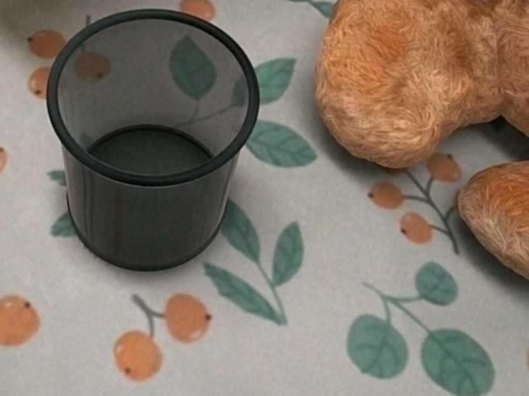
The estimate for the length of the black cup is 0.128 m.
The black cup lies at roughly 0.428 m from the camera.
A gripper closing on the black cup needs an opening of about 0.084 m.
